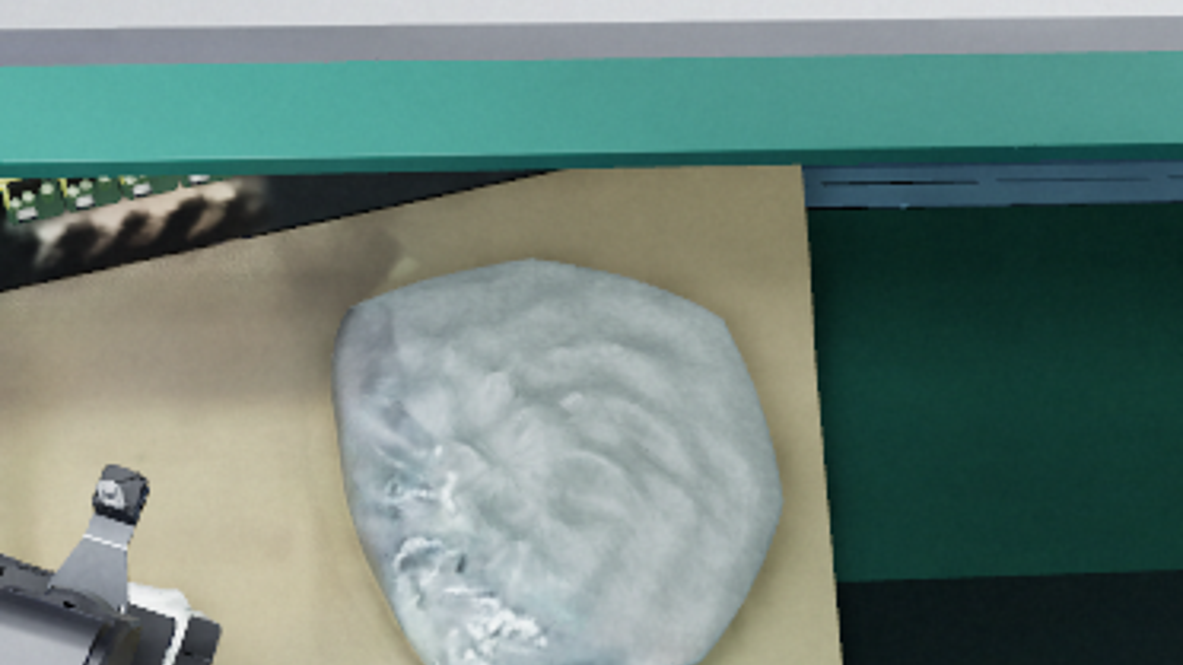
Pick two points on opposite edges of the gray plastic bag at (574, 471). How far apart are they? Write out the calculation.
Real span: about 26.9 cm
Endpoints: (359, 544), (763, 409)
Apparent span = sqrt((763 - 359)^2 + (544 - 409)^2) = 426 px
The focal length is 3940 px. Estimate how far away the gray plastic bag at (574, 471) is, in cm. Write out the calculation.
Depth = focal length * real span / apparent span = 3940 * 26.9 / 426 = 248.8 cm
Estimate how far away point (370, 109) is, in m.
2.04
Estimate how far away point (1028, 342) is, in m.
2.59
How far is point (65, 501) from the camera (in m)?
2.44
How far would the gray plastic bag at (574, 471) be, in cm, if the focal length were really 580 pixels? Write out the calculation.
Depth = focal length * real span / apparent span = 580 * 26.9 / 426 = 36.6 cm
